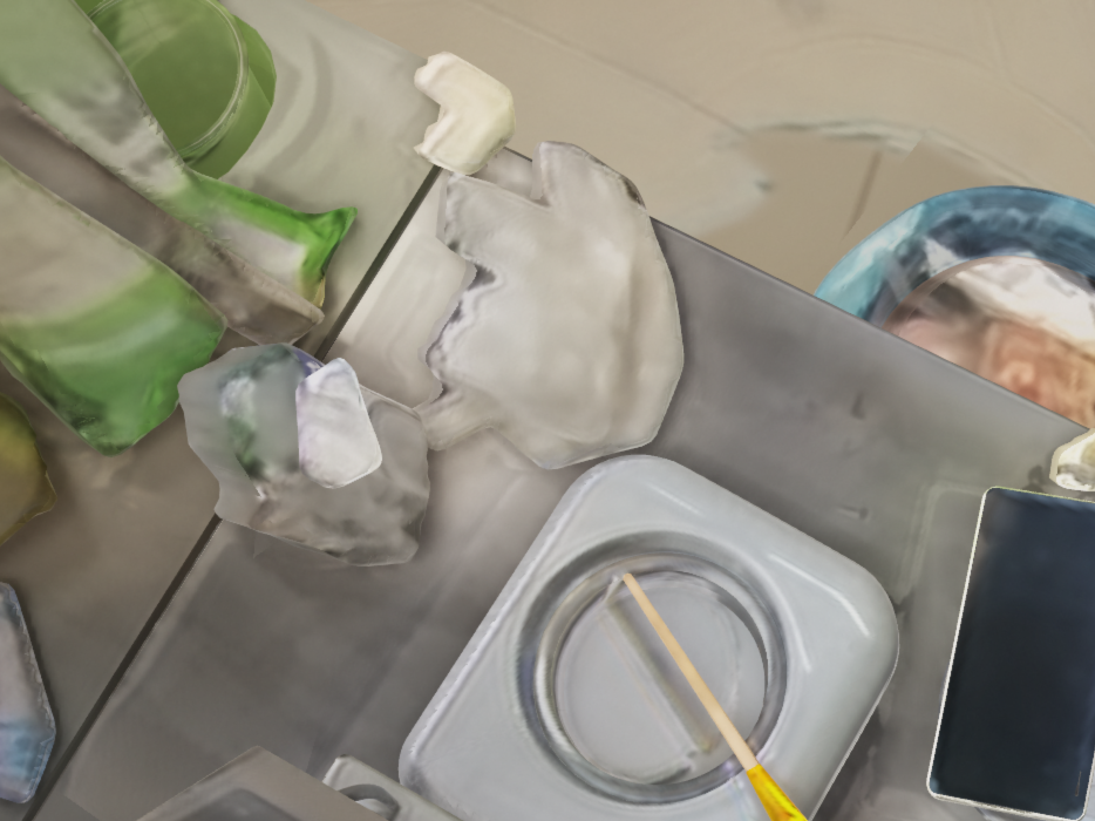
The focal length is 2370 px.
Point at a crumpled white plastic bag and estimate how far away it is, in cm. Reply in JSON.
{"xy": [514, 338], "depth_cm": 129.1}
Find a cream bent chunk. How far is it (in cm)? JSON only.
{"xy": [466, 147], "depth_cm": 134.8}
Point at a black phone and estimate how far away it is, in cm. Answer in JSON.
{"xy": [1017, 705], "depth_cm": 117.2}
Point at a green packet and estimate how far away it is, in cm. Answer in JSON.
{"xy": [113, 296], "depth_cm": 128.2}
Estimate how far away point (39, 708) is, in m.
1.283
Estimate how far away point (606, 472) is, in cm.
124.5
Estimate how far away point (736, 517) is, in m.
1.228
